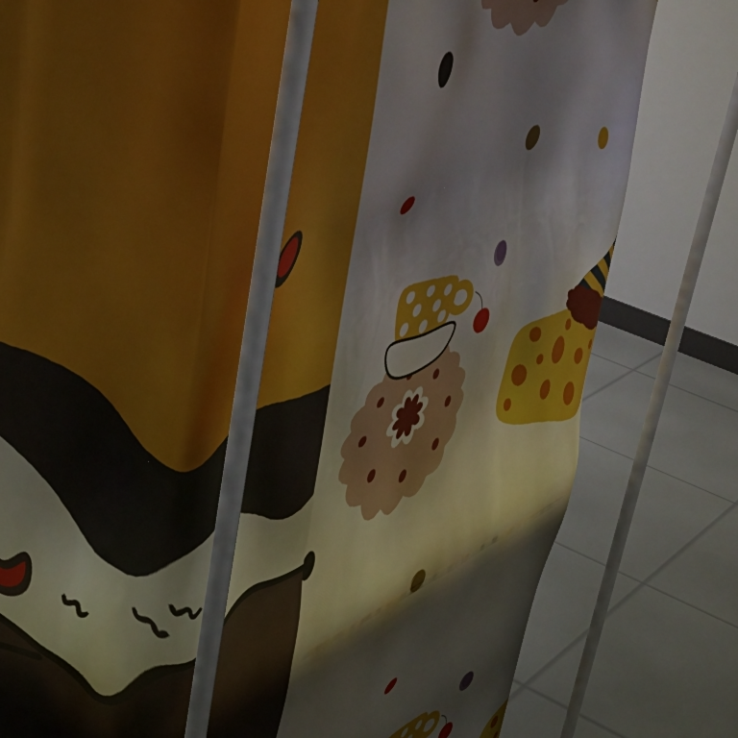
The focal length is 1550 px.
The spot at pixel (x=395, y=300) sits 1.88 m from the camera.
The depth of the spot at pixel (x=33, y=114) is 1.59 m.
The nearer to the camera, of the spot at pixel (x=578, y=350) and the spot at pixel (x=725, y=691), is the spot at pixel (x=578, y=350).
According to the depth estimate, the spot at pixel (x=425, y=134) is 1.78 m from the camera.
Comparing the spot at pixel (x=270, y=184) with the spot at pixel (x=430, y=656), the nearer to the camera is the spot at pixel (x=270, y=184).
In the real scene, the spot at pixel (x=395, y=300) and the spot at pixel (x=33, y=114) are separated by 0.51 m, point to point.
